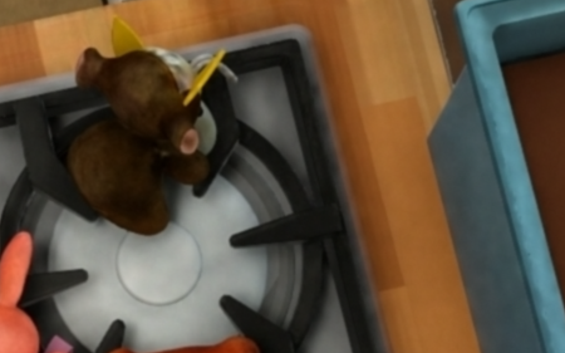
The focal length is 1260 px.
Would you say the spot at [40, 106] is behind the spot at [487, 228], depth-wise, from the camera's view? Yes
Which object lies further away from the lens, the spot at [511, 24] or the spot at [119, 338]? The spot at [119, 338]
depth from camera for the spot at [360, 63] 494 mm
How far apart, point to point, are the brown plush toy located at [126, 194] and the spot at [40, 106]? 49 mm
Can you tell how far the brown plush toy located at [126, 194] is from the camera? 418 mm
